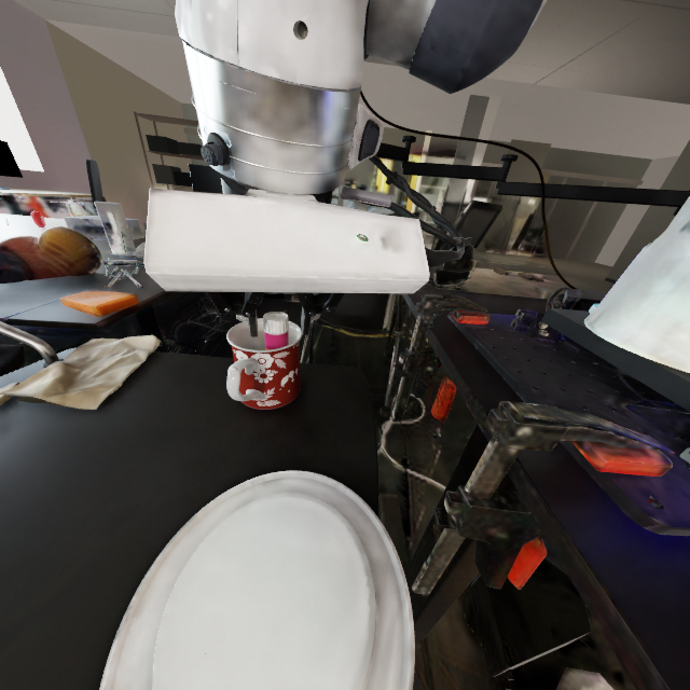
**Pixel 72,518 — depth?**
It's roughly 0.212 m from the lens.

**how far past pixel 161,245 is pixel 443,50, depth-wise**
Close to 0.043 m.

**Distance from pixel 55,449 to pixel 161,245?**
I get 0.318 m.

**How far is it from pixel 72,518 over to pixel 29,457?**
Looks like 0.103 m.

